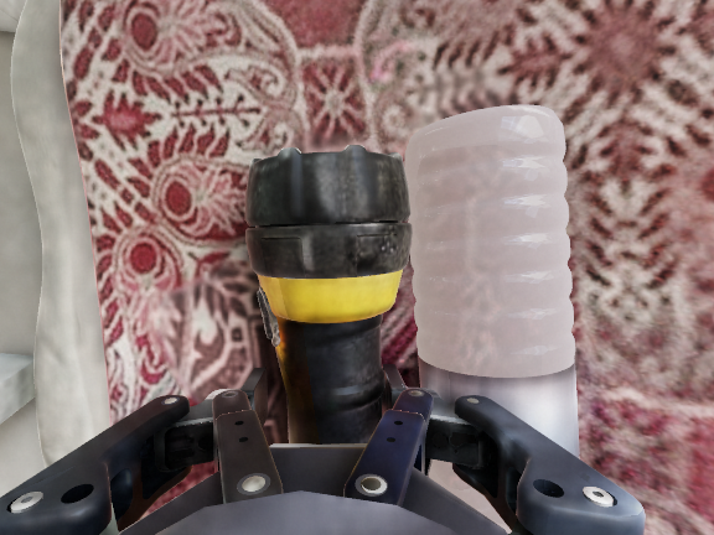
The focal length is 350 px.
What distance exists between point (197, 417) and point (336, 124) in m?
0.14

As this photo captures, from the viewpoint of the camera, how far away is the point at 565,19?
159mm

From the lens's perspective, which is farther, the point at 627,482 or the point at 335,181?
the point at 627,482

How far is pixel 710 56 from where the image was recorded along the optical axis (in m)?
0.14

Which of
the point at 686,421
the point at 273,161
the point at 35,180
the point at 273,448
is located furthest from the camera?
the point at 35,180

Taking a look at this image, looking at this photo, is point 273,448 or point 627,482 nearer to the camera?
point 273,448

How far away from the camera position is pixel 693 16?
5.74 inches

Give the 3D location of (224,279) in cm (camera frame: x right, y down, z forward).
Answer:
(-6.1, 0.5, 15.8)

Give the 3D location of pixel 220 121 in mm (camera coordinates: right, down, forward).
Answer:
(-62, -65, 155)

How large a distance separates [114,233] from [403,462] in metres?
0.15

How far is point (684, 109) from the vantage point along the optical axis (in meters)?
0.14

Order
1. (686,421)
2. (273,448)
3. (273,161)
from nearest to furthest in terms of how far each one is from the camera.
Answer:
(273,448), (273,161), (686,421)

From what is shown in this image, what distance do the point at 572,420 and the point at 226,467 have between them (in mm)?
123

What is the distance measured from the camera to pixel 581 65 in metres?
0.16

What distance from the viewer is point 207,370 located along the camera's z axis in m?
0.16

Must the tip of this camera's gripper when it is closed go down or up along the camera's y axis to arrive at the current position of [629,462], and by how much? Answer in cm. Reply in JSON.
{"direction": "down", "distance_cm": 2.7}

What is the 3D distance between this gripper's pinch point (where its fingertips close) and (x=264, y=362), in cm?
3.4

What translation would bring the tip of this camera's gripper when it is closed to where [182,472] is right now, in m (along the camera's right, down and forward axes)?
(-0.043, 0.014, -0.061)

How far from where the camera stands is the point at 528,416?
129 mm

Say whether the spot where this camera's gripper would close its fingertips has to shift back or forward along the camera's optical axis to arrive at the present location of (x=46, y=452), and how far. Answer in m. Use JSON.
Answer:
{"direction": "forward", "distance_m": 0.027}

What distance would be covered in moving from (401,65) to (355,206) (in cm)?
10.0

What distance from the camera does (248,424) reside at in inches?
3.88

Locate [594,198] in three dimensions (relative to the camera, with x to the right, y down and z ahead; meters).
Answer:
(0.100, -0.029, 0.158)

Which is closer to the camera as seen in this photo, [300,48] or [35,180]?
[300,48]

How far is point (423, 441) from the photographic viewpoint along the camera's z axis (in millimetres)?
106

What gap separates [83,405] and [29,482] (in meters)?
0.14

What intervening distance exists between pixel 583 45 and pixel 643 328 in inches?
4.76
